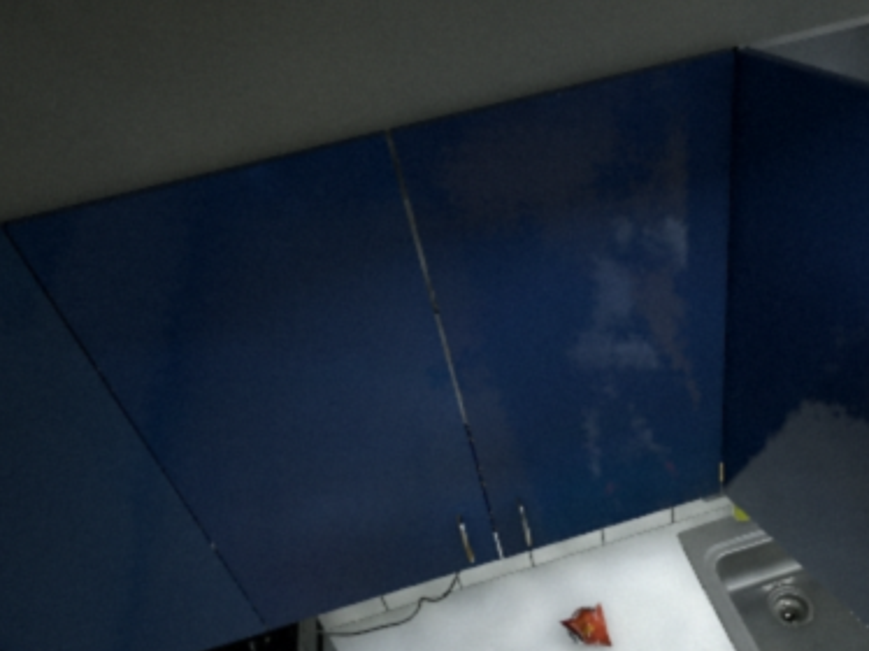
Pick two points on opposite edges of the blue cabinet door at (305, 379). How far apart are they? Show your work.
Actual size ≈ 42.9 cm
Edge pixels: (137, 425), (441, 342)
Apparent size = √((441 − 137)² + (425 − 342)²) = 315 px
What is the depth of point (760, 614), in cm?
198.0
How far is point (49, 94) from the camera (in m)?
0.786
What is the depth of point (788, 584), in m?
2.037
